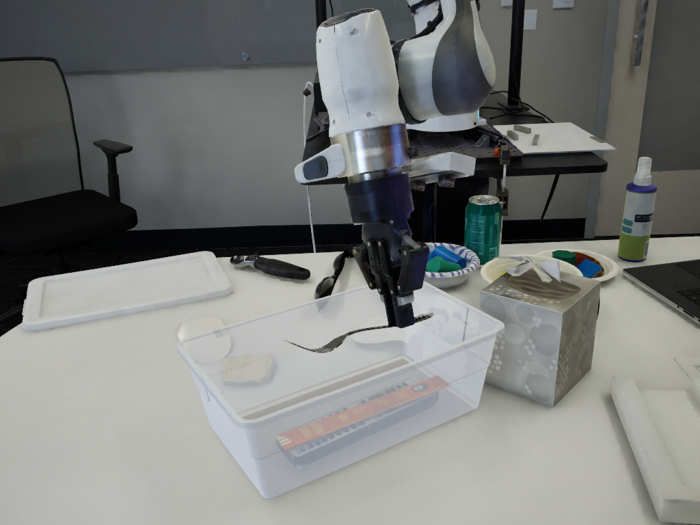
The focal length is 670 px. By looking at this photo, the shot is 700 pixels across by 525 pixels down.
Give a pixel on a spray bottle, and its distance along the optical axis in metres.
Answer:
(638, 232), 1.201 metres

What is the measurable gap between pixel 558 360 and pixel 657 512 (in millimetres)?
199

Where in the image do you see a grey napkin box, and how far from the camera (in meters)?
[563,310], 0.776 meters

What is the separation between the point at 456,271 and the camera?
1.125 metres

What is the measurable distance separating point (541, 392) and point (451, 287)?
0.356 metres

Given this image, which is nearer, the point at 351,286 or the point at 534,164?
the point at 351,286

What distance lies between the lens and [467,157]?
0.761 metres

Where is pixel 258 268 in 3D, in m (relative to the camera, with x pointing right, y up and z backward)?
(-0.167, -0.012, -1.236)

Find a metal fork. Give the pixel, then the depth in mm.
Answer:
(325, 348), 749 mm

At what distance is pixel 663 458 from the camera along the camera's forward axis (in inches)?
26.99

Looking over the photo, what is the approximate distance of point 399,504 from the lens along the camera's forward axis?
67.8 cm

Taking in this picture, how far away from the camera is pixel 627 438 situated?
29.98 inches

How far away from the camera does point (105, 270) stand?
124.8cm

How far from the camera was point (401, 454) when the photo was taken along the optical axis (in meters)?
0.749

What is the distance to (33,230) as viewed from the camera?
92.70 inches

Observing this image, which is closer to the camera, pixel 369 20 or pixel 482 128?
pixel 369 20

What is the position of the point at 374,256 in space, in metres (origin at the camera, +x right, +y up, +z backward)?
(0.029, 0.008, -0.781)

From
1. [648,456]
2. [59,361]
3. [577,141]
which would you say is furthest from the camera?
[577,141]

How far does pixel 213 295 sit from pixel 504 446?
1.904 ft

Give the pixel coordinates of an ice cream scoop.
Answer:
(287, 268)

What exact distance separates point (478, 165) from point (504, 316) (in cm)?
57.5
